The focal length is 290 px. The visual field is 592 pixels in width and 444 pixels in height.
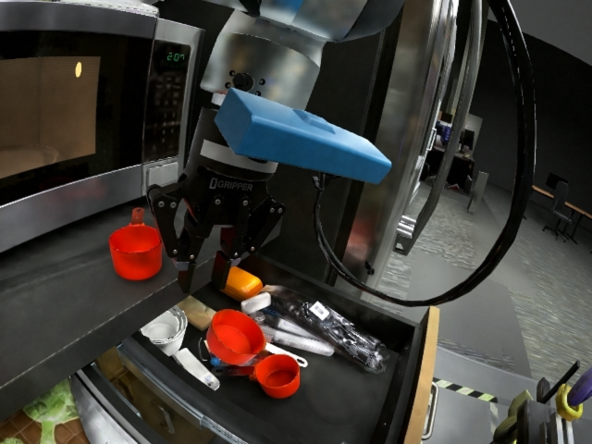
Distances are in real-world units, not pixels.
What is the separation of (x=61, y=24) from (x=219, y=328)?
0.45m

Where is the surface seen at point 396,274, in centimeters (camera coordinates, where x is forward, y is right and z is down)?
(205.4, 75.2, 39.1)

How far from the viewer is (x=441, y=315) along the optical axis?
166.9 centimetres

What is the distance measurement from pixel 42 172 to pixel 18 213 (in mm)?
59

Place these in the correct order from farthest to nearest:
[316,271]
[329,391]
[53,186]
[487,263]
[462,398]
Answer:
1. [462,398]
2. [316,271]
3. [329,391]
4. [53,186]
5. [487,263]

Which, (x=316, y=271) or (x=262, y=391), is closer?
(x=262, y=391)

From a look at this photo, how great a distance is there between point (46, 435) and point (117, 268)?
0.21 meters

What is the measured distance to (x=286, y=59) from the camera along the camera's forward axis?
6.95 inches

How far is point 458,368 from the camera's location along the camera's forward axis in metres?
1.26

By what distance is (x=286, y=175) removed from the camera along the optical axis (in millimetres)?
499

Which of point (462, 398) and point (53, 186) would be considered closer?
point (53, 186)

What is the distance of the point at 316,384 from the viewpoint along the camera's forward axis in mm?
362

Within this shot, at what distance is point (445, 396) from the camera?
1088 millimetres

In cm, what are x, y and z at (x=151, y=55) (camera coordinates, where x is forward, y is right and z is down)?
(33.8, -21.2, -24.5)

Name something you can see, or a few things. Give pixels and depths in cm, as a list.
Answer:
- small red measuring cup (273, 376): 35.4 cm
- drawer (131, 421): 19.9 cm
- appliance door (383, 206): 43.5 cm
- white utensil (276, 326): 43.2 cm
- clear plastic bag (372, 357): 39.1 cm

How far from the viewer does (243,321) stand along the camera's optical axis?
1.306 feet

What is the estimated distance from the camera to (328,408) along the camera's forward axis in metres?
0.33

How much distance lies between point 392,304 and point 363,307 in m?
1.42
